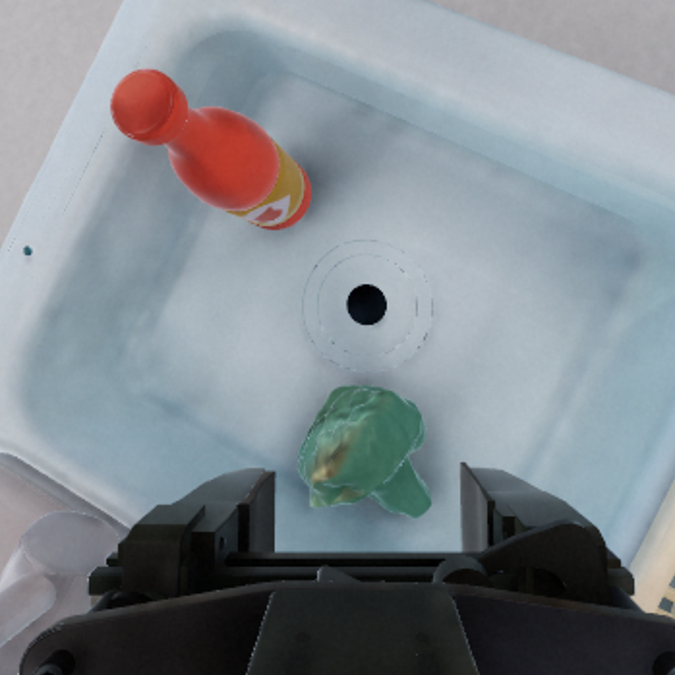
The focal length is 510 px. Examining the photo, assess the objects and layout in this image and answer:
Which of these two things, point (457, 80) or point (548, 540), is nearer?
point (548, 540)

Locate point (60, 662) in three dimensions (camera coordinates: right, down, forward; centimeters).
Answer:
(-4.0, 4.5, 8.3)

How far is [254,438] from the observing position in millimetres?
238

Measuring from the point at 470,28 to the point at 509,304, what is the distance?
0.11 meters

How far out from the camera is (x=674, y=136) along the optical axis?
0.479ft

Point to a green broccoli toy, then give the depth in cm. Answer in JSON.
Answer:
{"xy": [364, 438], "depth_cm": 18.2}

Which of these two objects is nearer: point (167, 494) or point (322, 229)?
point (167, 494)

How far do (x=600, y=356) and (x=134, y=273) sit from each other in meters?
0.20

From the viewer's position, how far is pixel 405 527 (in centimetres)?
22.7

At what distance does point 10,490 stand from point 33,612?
70mm

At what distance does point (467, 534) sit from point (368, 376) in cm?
9.5

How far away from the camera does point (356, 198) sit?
0.724ft

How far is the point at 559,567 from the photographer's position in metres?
0.09

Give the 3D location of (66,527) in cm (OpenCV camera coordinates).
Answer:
(-7.3, 4.9, 15.1)

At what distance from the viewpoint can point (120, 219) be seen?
0.20 metres

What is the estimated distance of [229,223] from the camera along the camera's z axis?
232 mm

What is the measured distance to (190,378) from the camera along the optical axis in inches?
9.51
